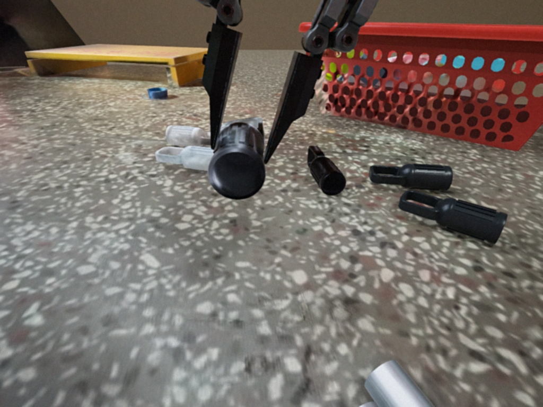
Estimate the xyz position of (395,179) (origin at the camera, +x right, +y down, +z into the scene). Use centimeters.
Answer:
(13.2, -2.5, 33.1)

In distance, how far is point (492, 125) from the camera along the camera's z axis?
1.486 ft

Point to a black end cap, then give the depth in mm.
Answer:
[477, 219], 256 mm

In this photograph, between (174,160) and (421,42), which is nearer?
(174,160)

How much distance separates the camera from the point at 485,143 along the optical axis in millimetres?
464

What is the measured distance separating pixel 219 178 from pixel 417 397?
0.443 ft

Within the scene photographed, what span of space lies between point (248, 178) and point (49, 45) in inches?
52.67

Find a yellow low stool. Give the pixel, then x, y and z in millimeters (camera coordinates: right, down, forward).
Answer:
(75, 55), at (-529, -398, 835)

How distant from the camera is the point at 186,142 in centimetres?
43.5

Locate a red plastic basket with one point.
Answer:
(423,37)

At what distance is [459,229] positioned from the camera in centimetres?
26.8

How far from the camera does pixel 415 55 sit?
45.0cm

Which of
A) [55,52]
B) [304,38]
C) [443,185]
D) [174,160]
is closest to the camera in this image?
[304,38]

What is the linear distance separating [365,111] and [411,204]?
317mm

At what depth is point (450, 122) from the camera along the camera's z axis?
0.474m

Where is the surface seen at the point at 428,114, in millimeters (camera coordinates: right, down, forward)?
(253, -143, 497)

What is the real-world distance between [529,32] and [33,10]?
1458 mm

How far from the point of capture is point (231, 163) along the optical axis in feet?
0.603

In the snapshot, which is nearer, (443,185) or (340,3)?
(340,3)

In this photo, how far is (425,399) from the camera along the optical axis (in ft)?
0.448
